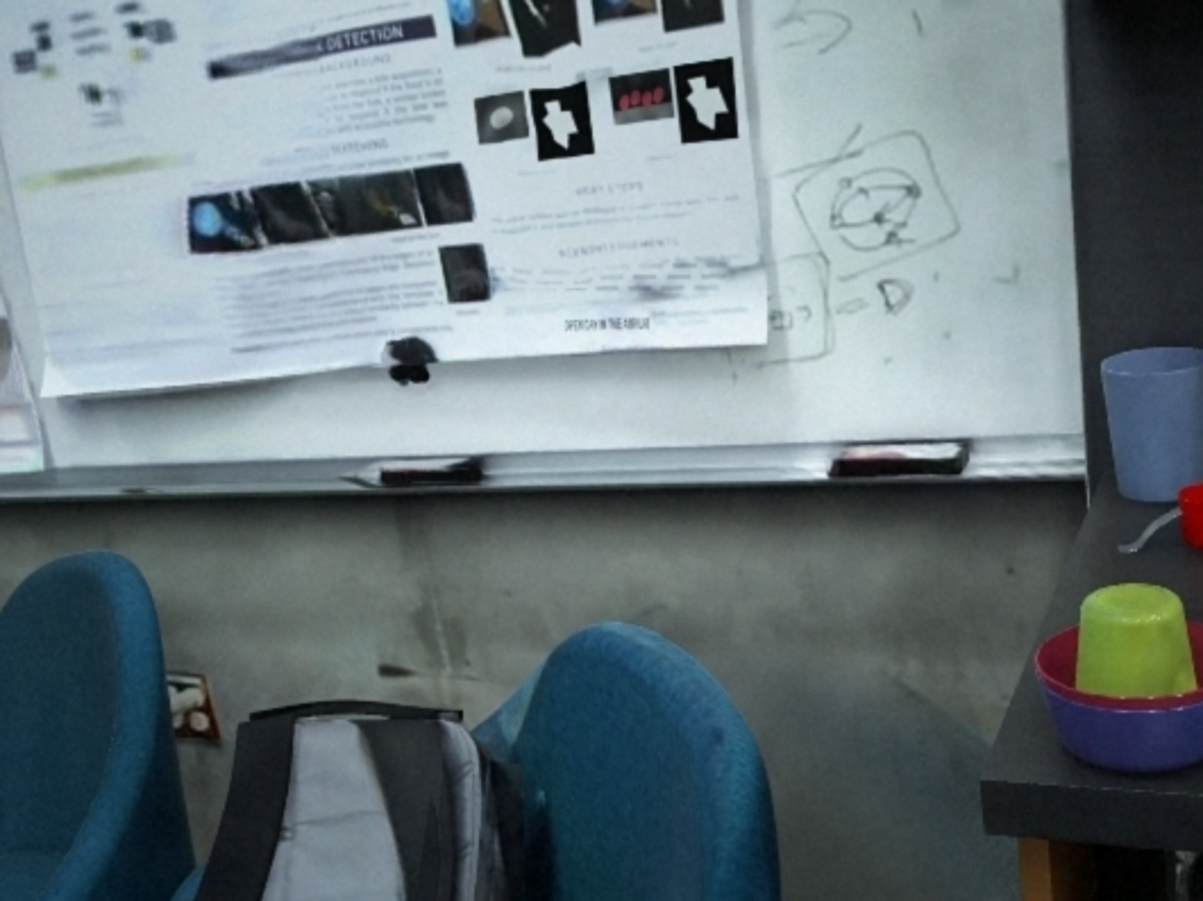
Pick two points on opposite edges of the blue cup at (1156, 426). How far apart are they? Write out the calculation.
Actual span ≈ 14.3 cm
Opposite edges: (1156, 347), (1156, 501)
Span in pixels = 501 − 347 = 154 px
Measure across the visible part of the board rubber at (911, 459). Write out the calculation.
Actual span ≈ 14.9 cm
Opposite edges: (826, 462), (968, 458)
Span in pixels = √((968 − 826)² + (462 − 458)²) = 142 px
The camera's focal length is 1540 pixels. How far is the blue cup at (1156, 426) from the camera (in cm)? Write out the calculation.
Distance = focal length × actual span / span in pixels = 1540 × 14.3 / 154 = 143.0 cm
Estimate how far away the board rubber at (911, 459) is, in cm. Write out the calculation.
Distance = focal length × actual span / span in pixels = 1540 × 14.9 / 142 = 161.6 cm
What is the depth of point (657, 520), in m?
1.871
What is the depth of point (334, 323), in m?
1.929
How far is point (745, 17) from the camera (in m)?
1.591
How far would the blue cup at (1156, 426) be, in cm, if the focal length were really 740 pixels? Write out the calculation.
Distance = focal length × actual span / span in pixels = 740 × 14.3 / 154 = 68.7 cm
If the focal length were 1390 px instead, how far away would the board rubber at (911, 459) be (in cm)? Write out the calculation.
Distance = focal length × actual span / span in pixels = 1390 × 14.9 / 142 = 145.9 cm
